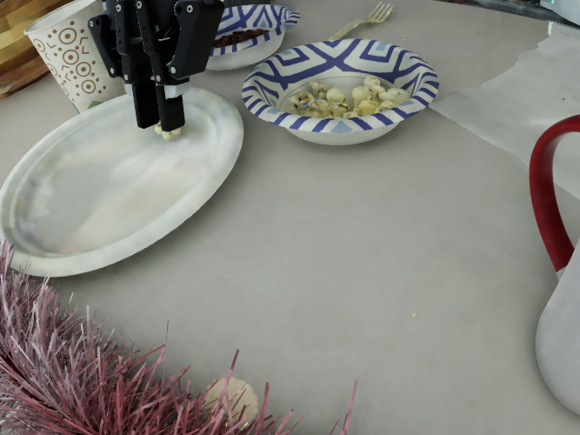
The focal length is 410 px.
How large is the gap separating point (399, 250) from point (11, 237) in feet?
0.875

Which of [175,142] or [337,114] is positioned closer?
[337,114]

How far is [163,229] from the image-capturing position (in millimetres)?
230

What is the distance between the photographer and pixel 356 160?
0.276 metres

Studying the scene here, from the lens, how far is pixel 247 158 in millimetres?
295

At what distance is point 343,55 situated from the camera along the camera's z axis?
1.116 ft

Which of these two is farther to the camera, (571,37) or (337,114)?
(571,37)

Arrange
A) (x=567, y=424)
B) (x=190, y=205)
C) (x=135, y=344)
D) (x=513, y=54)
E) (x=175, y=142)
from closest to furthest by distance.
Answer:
(x=567, y=424), (x=135, y=344), (x=190, y=205), (x=175, y=142), (x=513, y=54)

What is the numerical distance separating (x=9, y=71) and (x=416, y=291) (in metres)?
0.581

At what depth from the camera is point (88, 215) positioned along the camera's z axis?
278mm

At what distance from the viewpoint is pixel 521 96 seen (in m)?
0.304

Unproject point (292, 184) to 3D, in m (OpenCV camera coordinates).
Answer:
(0.002, -0.021, 0.268)

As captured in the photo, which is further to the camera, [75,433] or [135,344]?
[135,344]

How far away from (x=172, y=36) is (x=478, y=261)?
10.40 inches

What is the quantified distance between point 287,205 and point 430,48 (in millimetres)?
256

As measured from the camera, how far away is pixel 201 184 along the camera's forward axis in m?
0.251

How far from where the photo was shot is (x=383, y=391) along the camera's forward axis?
0.168 meters

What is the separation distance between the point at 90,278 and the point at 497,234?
0.815 feet

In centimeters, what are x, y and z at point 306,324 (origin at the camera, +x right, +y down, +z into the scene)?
(0.8, 5.3, 19.8)

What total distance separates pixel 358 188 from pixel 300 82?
0.446ft

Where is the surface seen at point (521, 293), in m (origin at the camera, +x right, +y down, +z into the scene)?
(0.120, 0.039, 0.187)

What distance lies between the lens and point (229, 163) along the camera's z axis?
263 millimetres

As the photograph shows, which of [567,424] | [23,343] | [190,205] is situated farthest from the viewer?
[190,205]
